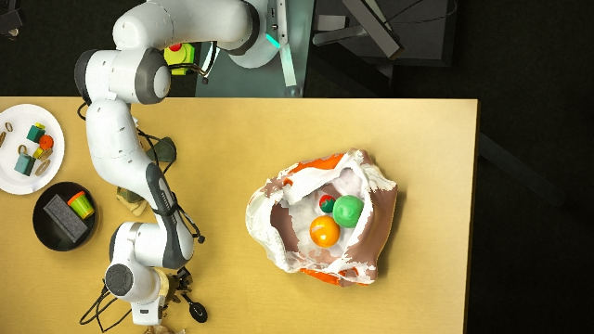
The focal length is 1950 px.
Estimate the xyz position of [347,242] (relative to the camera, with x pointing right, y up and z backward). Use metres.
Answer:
(0.112, -0.168, -4.311)

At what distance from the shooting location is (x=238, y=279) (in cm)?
456.4

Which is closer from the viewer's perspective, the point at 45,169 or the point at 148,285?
the point at 148,285

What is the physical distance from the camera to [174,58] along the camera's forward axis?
4.76 metres

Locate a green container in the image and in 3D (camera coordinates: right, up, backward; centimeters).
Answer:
[85, 209], at (-50.8, -10.2, -468.3)

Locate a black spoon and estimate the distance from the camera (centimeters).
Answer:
[198,309], 458.5 centimeters

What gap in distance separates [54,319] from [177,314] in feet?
1.07

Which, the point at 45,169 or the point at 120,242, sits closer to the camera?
the point at 120,242

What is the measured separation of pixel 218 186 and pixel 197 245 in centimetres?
14.8

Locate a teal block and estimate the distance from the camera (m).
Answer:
(22,167), 4.776 m

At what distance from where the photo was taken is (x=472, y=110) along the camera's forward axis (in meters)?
4.44

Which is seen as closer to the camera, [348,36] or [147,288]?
[147,288]

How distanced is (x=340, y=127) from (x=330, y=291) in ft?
1.26

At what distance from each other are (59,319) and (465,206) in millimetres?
1040

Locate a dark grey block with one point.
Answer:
[58, 211]

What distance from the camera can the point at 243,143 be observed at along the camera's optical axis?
4620 millimetres

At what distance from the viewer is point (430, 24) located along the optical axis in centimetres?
539.1

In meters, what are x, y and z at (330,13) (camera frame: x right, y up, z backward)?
(0.096, 0.434, -5.500)

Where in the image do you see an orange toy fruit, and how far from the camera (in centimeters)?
(324, 237), 444.2 centimeters

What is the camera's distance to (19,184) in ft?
15.75

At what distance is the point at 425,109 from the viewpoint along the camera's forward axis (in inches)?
176.24

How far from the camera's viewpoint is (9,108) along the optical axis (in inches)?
190.37
